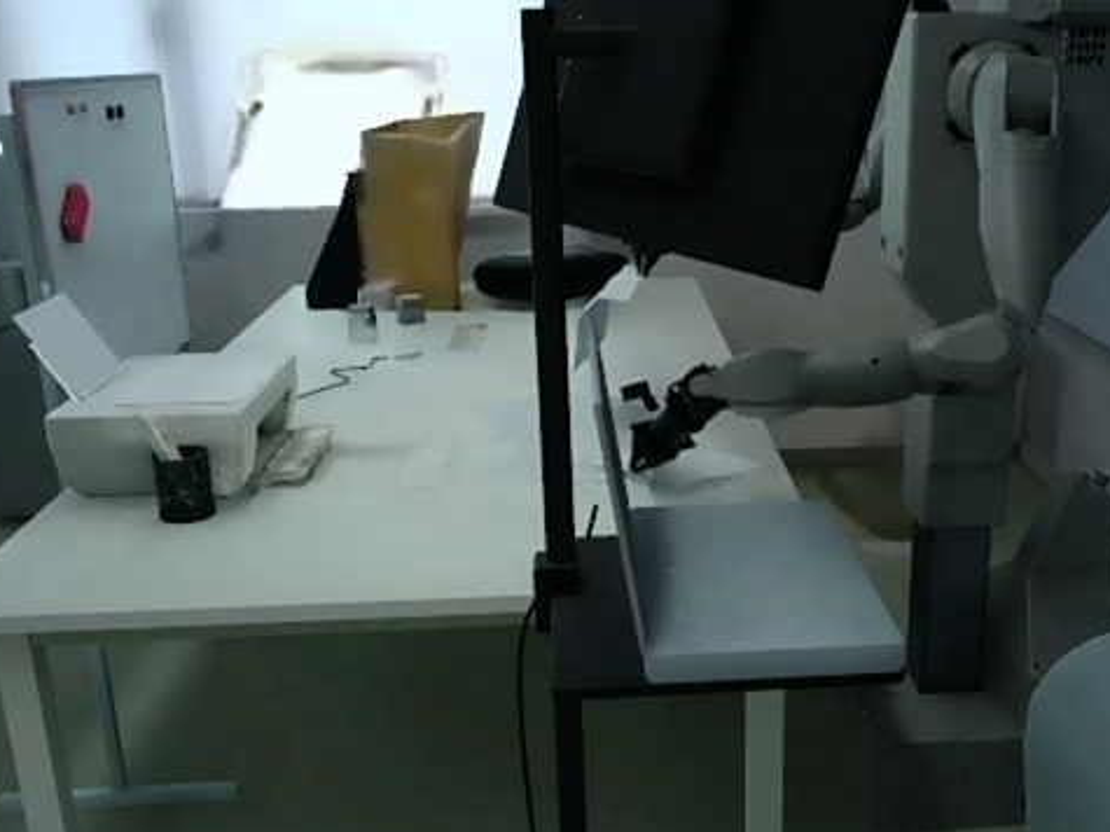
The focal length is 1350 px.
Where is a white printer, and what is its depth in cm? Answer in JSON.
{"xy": [99, 468], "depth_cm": 208.5}
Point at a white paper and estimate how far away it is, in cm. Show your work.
Position in the image: (73, 330)
Edges: (37, 304), (100, 380)
Size in the image = √((100 − 37)² + (380 − 304)²) = 99 px
Actual size ≈ 15.3 cm
Depth = focal length × actual size / size in the image = 1350 × 15.3 / 99 = 208.6 cm
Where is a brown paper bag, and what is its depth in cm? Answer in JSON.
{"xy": [398, 260], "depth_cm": 356.4}
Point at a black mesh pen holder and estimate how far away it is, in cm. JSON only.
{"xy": [174, 510], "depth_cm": 202.6}
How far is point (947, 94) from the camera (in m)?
2.195
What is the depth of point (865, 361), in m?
1.986
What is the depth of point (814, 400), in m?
2.022
